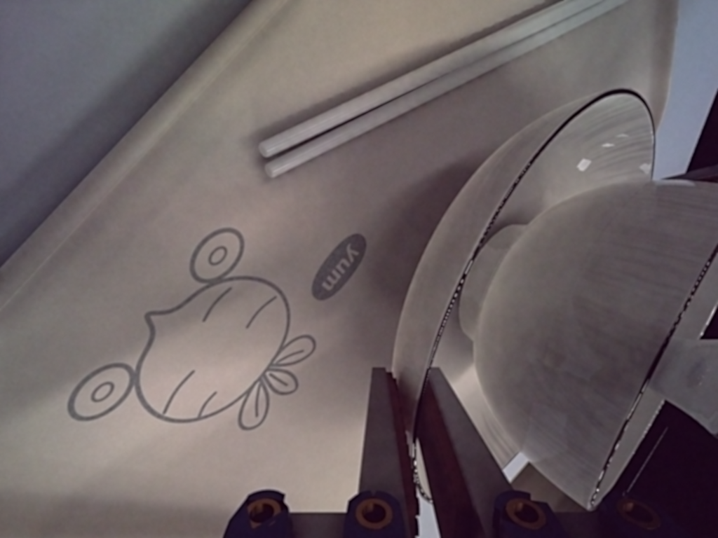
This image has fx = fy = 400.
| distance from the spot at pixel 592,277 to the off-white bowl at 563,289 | 0.8 cm |
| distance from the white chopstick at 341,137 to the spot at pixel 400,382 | 7.9 cm |
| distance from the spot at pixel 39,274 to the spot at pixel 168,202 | 3.3 cm |
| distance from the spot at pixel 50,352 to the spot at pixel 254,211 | 6.4 cm |
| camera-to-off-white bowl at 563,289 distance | 10.9 cm |
